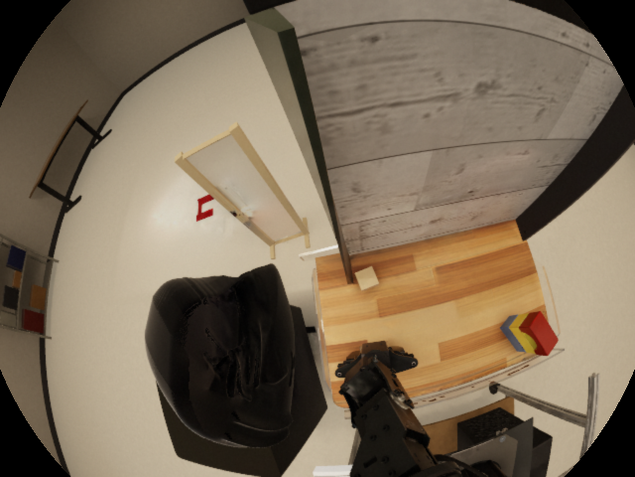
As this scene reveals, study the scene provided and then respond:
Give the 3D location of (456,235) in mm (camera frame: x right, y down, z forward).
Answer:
(237, -6, 354)

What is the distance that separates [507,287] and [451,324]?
121 millimetres

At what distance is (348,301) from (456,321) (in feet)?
0.583

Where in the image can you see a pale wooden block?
(369, 279)

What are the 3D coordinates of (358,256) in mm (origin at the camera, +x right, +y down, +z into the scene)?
(67, 30, 382)

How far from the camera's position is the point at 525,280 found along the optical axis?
293 millimetres

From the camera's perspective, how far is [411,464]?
0.080 meters

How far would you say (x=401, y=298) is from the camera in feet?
1.124

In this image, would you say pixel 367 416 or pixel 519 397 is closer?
pixel 367 416

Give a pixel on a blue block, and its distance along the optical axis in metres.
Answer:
(509, 335), 0.260 metres

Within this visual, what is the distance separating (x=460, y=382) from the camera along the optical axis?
0.270m

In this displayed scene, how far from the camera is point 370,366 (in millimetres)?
187

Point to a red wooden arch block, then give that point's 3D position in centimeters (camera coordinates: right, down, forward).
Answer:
(536, 320), at (28.5, 10.7, 20.1)

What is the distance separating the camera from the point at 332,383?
0.319 m

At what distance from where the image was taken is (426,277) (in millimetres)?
344

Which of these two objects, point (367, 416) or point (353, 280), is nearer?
point (367, 416)

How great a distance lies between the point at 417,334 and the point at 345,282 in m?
0.141

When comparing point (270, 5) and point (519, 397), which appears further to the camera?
point (519, 397)

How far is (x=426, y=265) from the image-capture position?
0.350m

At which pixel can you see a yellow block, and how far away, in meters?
(530, 347), 0.215 meters

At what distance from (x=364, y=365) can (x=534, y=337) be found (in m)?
0.243
